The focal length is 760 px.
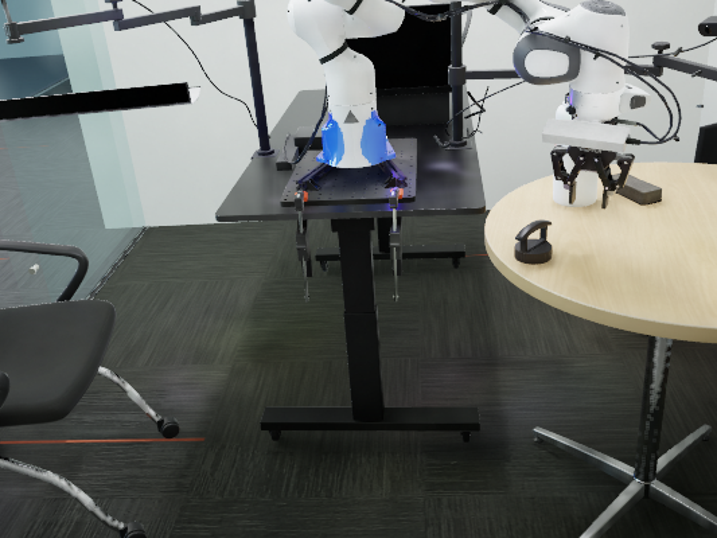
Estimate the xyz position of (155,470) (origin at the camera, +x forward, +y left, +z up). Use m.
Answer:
(2.001, 0.538, -0.533)

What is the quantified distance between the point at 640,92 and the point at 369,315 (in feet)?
2.704

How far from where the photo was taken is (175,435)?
6.940ft

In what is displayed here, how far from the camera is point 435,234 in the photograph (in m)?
3.237

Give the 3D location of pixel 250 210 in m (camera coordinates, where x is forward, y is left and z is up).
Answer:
(1.703, 0.242, 0.132)

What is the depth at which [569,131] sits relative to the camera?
1239mm

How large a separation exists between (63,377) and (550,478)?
3.842 feet

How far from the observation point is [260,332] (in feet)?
8.545

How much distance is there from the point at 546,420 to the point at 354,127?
96.7 cm

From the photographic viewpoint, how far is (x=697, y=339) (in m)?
1.173

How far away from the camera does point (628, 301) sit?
1.244 meters

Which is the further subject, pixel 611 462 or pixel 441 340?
pixel 441 340

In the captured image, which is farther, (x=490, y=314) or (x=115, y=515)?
(x=490, y=314)

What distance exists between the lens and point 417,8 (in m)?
1.989

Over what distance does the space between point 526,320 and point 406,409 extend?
2.368 ft

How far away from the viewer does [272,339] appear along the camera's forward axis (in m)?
2.558

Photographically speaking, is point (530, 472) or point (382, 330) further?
point (382, 330)
